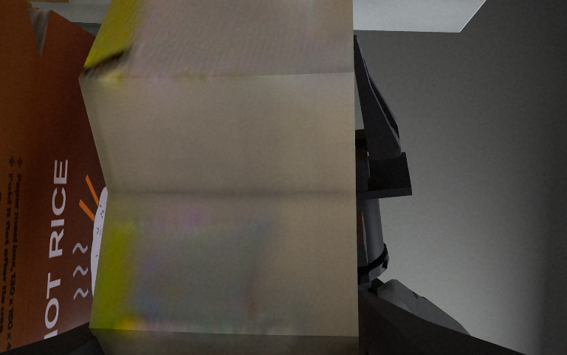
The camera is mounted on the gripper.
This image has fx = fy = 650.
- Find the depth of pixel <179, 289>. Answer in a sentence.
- In camera coordinates, pixel <179, 289> has a depth of 10.8 centimeters.
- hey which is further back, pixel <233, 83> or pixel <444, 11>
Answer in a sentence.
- Between pixel <233, 83> and pixel <444, 11>, the more distant from the lens is pixel <444, 11>.
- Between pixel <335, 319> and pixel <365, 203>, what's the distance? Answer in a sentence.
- Going straight from pixel <335, 319> to pixel <365, 203> covers 34.3 centimeters.
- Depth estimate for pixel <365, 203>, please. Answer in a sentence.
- The camera is separated from pixel <365, 203> by 44.2 centimeters.
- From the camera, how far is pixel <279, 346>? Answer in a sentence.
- Pixel <279, 346> is at a depth of 10.6 centimeters.
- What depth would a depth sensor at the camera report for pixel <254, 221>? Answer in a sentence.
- The range from the camera to pixel <254, 221> is 11.1 centimeters.
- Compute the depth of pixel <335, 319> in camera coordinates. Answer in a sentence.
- Along the camera's viewing axis, pixel <335, 319> is 10.3 centimeters out.
